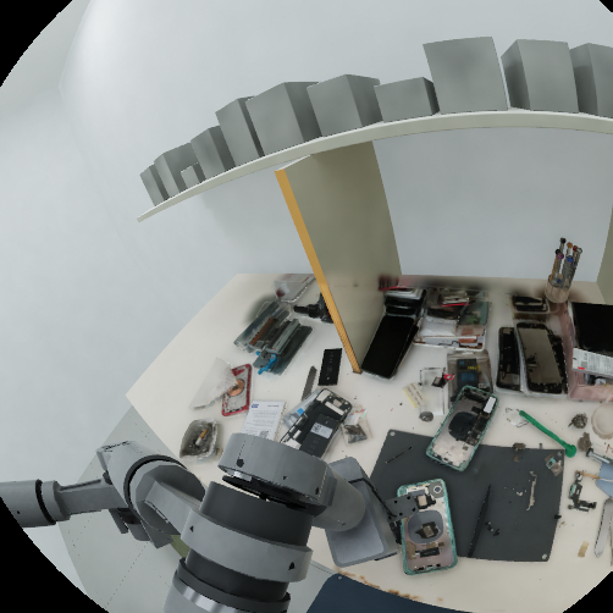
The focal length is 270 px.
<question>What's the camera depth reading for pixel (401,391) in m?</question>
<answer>0.479 m</answer>
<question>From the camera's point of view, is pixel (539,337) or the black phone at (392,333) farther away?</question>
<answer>The black phone at (392,333)</answer>
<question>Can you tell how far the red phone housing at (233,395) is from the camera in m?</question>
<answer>0.625 m</answer>
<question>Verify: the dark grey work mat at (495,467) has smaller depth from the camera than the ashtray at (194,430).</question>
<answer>Yes</answer>
